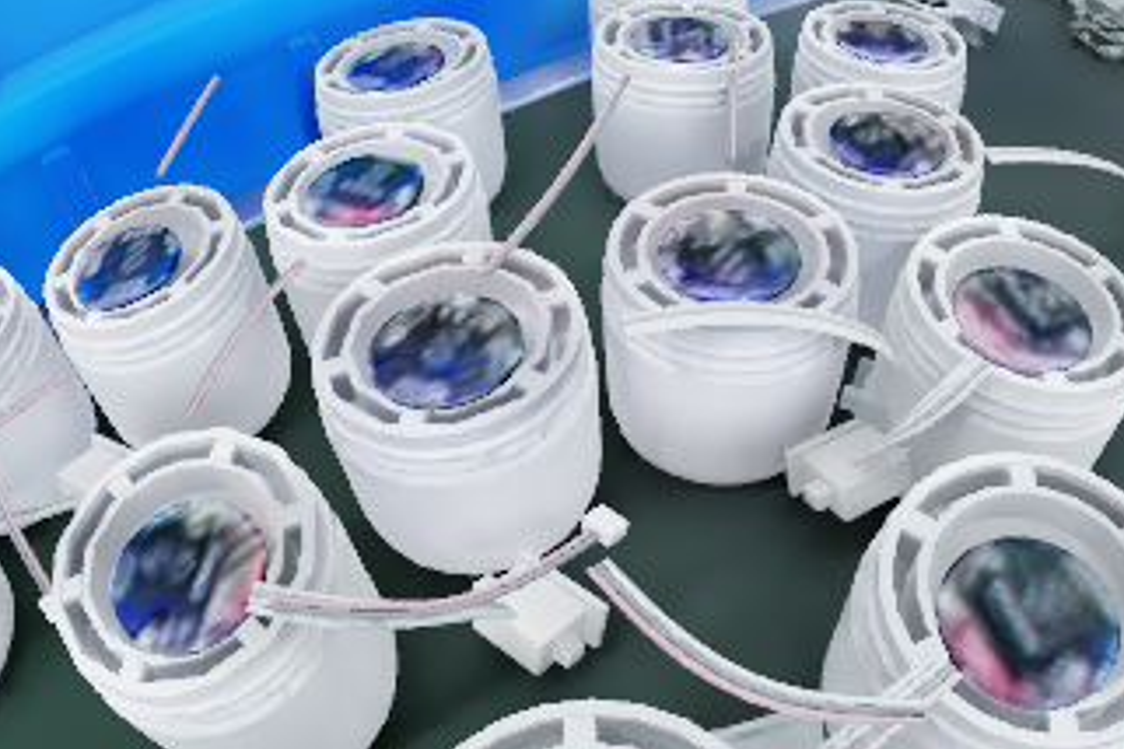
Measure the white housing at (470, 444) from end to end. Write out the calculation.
Physical size ≈ 6.7 cm
Opposite edges: (427, 248), (498, 570)
Apparent size = √((498 - 427)² + (570 - 248)²) = 330 px
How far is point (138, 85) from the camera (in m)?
0.197
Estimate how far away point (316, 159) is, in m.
0.193
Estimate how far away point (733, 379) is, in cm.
15.9
